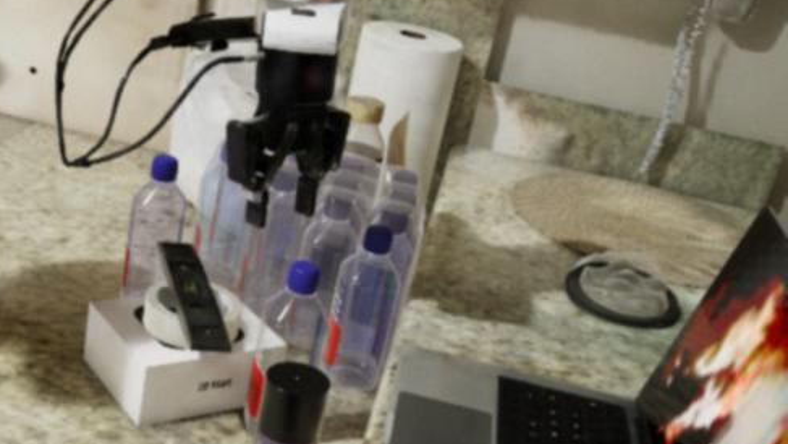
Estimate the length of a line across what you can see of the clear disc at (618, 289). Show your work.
Real size: about 12.6 cm
Opposite edges: (565, 286), (672, 292)
Size in the image = sqrt((672 - 565)^2 + (292 - 286)^2) = 107 px
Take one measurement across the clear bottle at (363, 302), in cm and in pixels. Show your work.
Real size: about 15.4 cm
Opposite edges: (344, 388), (375, 254)
Size in the image = sqrt((375 - 344)^2 + (388 - 254)^2) = 138 px
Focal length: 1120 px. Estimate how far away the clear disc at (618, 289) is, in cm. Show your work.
Distance = focal length * real size / size in the image = 1120 * 12.6 / 107 = 131.9 cm
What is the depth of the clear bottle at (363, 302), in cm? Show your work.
Distance = focal length * real size / size in the image = 1120 * 15.4 / 138 = 125.0 cm
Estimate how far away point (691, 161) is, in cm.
165.8
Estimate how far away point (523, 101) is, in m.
1.68
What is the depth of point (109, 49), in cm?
177.6
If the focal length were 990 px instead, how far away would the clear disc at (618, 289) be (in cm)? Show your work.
Distance = focal length * real size / size in the image = 990 * 12.6 / 107 = 116.6 cm
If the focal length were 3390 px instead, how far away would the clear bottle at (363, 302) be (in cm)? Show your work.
Distance = focal length * real size / size in the image = 3390 * 15.4 / 138 = 378.3 cm
